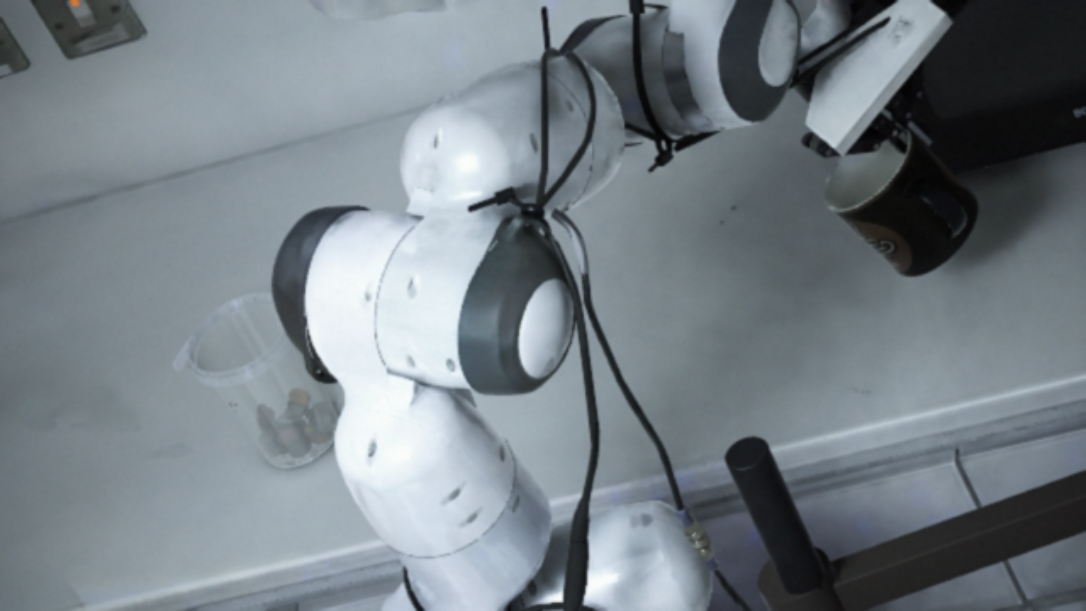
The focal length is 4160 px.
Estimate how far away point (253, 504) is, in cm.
361.0
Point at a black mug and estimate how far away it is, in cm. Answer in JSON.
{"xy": [879, 187], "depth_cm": 337.9}
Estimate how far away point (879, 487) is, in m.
3.418
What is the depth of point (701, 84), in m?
3.063
